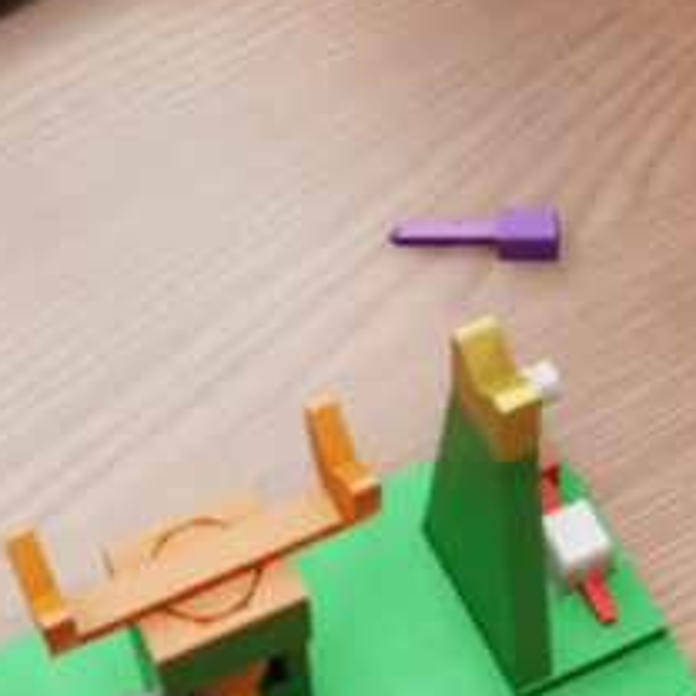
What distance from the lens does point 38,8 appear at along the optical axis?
2.814 ft

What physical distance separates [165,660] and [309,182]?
274mm

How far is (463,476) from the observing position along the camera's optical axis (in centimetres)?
62.7

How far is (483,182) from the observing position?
80.7cm

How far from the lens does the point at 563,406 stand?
29.74 inches

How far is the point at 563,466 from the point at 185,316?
152 millimetres

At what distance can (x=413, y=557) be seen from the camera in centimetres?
70.5

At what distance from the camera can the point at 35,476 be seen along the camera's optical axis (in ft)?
2.45

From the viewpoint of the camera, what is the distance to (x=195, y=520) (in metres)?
0.60

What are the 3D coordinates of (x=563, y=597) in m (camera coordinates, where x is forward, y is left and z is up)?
(0.687, -0.067, -0.078)

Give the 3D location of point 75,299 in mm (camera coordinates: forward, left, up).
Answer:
(786, 96, 17)

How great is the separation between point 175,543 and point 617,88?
0.31 metres

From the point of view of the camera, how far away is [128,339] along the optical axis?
77.6cm
